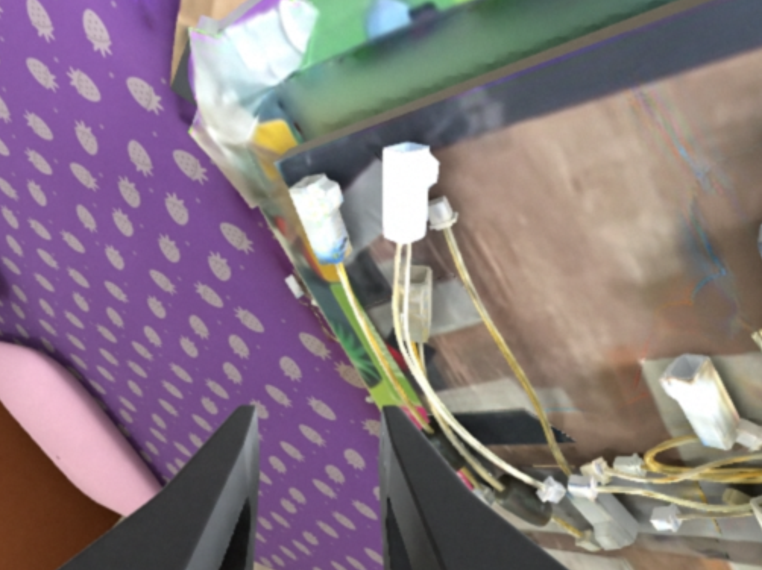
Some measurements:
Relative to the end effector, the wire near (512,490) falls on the right.
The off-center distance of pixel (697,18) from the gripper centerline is 8 cm right.
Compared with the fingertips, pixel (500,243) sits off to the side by 5 cm right.
